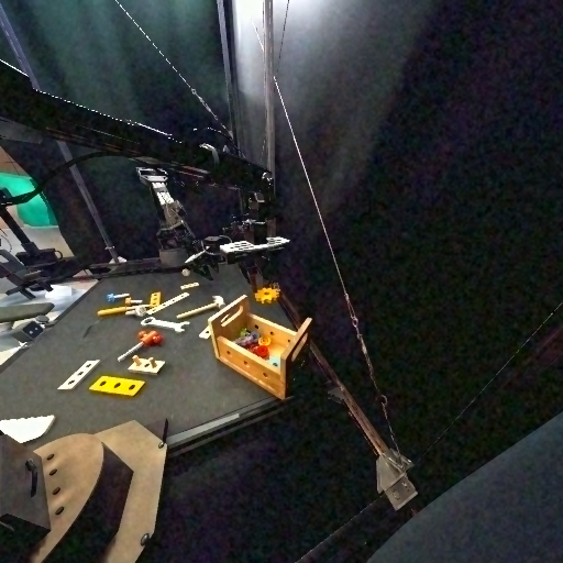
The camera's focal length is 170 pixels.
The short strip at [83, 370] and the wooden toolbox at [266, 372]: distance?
About 17.7 inches.
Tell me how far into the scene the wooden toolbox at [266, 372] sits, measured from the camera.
Looks like 14.1 inches.
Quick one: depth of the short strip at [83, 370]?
Around 16.3 inches.
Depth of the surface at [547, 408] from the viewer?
Close to 5.2 inches.
